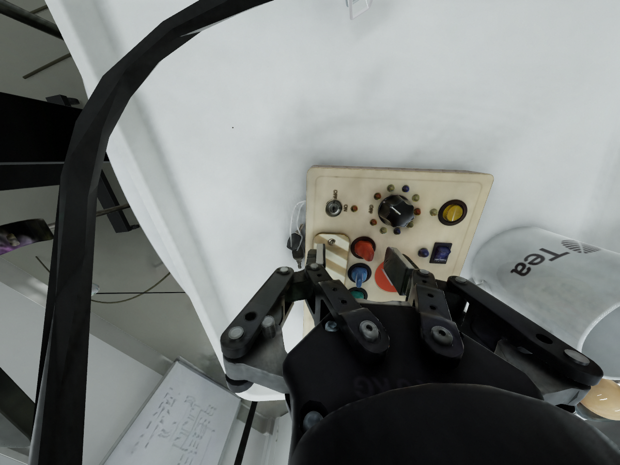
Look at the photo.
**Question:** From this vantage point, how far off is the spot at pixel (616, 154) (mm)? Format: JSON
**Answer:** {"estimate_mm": 169}

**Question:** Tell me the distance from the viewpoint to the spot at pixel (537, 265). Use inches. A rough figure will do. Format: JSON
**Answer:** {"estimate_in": 6}

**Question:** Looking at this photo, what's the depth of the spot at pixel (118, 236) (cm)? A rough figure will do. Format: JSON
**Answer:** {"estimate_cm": 106}

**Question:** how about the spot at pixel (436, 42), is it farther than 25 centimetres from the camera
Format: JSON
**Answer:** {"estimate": false}

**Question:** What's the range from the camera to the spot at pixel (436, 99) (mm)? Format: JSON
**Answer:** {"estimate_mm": 164}

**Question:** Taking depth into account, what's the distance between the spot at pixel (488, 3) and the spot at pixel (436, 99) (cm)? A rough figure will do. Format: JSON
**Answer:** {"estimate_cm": 6}

